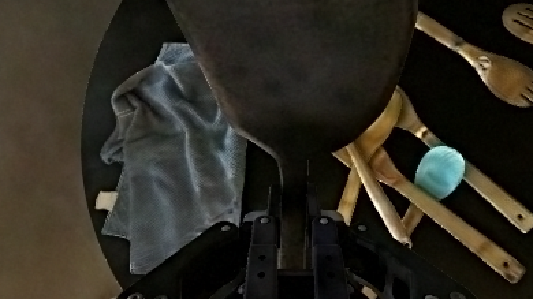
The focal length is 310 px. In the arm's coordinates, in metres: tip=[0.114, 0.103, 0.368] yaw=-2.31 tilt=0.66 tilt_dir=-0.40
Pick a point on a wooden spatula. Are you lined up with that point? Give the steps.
Wooden spatula: pixel (383, 205)
Where the gripper would land if lowered straight down: (338, 210)
Gap right in the picture: about 0.065 m
Gap up in the picture: about 0.005 m
Picture right, in the arm's axes = (cos(yaw), sin(yaw)) = (cos(-2.31), sin(-2.31)) = (-0.674, -0.739)
Picture up, in the arm's axes = (-sin(yaw), cos(yaw)) = (0.739, -0.674)
Move = gap right * picture right + gap up * picture up = 0.065 * (-0.674, -0.739) + 0.005 * (0.739, -0.674) = (-0.040, -0.051) m
Target = tip + move = (0.114, 0.103) + (-0.040, -0.051) = (0.074, 0.052) m
Length of the move = sqrt((-0.040)^2 + (-0.051)^2) = 0.065 m
Lined up (within 0.02 m)? 0.065 >= 0.02, so no
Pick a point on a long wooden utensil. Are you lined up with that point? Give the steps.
Long wooden utensil: pixel (384, 172)
Where the gripper would land if lowered straight down: (338, 210)
Gap right in the picture: about 0.072 m
Gap up in the picture: about 0.055 m
Picture right, in the arm's axes = (cos(yaw), sin(yaw)) = (cos(-2.31), sin(-2.31)) = (-0.674, -0.739)
Picture up, in the arm's axes = (-sin(yaw), cos(yaw)) = (0.739, -0.674)
Move = gap right * picture right + gap up * picture up = 0.072 * (-0.674, -0.739) + 0.055 * (0.739, -0.674) = (-0.008, -0.090) m
Target = tip + move = (0.114, 0.103) + (-0.008, -0.090) = (0.106, 0.013) m
Length of the move = sqrt((-0.008)^2 + (-0.090)^2) = 0.090 m
Lined up (within 0.02 m)? 0.090 >= 0.02, so no
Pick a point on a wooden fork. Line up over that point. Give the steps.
Wooden fork: pixel (502, 70)
Where the gripper would land if lowered straight down: (338, 210)
Gap right in the picture: about 0.256 m
Gap up in the picture: about 0.203 m
Picture right, in the arm's axes = (cos(yaw), sin(yaw)) = (cos(-2.31), sin(-2.31)) = (-0.674, -0.739)
Picture up, in the arm's axes = (-sin(yaw), cos(yaw)) = (0.739, -0.674)
Move = gap right * picture right + gap up * picture up = 0.256 * (-0.674, -0.739) + 0.203 * (0.739, -0.674) = (-0.023, -0.326) m
Target = tip + move = (0.114, 0.103) + (-0.023, -0.326) = (0.091, -0.223) m
Length of the move = sqrt((-0.023)^2 + (-0.326)^2) = 0.327 m
Lined up to begin with (within 0.02 m)? 0.327 >= 0.02, so no
